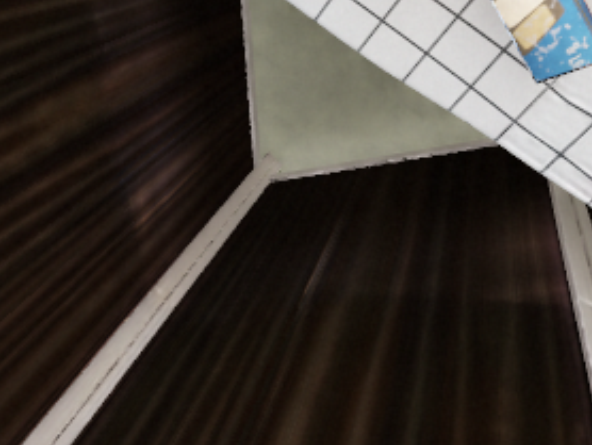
farther object (pixel (128, 331) | pixel (505, 35)):
pixel (128, 331)
line length pixel (9, 392) to pixel (586, 143) (cm):
55.8
dist pixel (128, 331) to pixel (488, 11) (cm):
52.9
